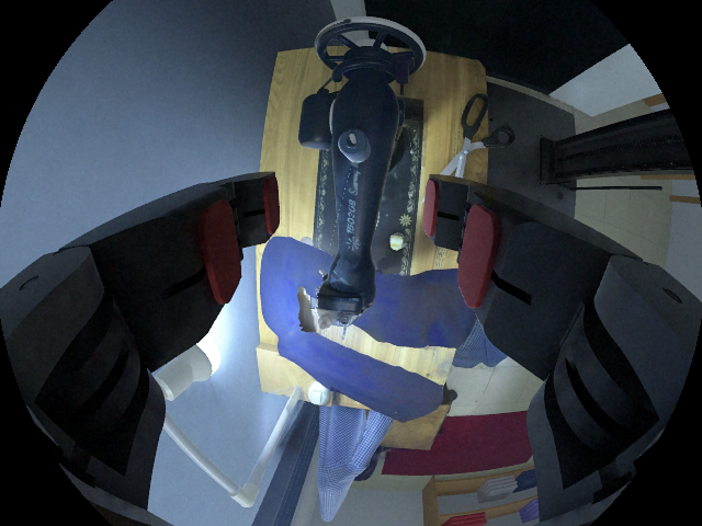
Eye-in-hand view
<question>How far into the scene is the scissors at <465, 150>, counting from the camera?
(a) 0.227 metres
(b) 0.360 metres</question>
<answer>b</answer>
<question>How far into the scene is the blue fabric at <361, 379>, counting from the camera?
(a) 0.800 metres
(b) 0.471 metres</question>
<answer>b</answer>
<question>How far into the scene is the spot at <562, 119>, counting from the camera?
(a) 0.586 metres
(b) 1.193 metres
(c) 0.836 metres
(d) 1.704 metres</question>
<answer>a</answer>
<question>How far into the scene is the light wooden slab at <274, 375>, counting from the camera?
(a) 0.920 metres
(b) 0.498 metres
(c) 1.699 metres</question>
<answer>b</answer>
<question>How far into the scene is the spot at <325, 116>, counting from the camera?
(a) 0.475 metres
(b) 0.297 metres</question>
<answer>b</answer>
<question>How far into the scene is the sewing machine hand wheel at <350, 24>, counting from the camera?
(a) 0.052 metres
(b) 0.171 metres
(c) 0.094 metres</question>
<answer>b</answer>
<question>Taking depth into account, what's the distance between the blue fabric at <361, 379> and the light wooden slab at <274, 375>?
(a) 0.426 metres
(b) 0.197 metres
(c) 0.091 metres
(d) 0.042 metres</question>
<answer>b</answer>
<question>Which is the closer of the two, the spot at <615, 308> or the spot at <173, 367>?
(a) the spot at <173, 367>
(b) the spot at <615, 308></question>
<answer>b</answer>
